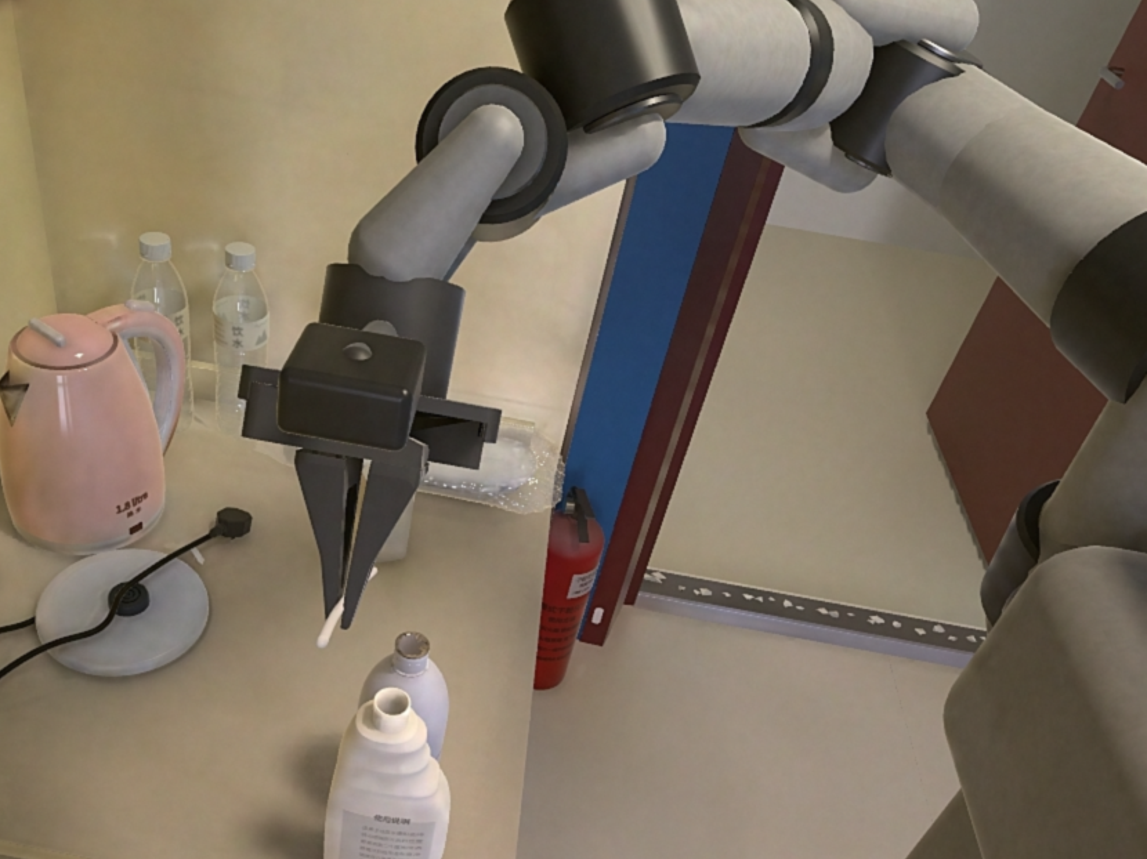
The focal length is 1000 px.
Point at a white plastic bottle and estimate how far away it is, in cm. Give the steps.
Position in the image: (371, 807)
Edge pixels: (331, 781), (450, 798)
Size in pixels = sqrt((450 - 331)^2 + (798 - 781)^2) = 120 px
Actual size ≈ 8.7 cm
Depth = focal length * actual size / size in pixels = 1000 * 8.7 / 120 = 72.5 cm
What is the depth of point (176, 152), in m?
1.05
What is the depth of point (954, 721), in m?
0.47
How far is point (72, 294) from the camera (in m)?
1.19
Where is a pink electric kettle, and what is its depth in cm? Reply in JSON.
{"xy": [54, 423], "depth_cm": 91.8}
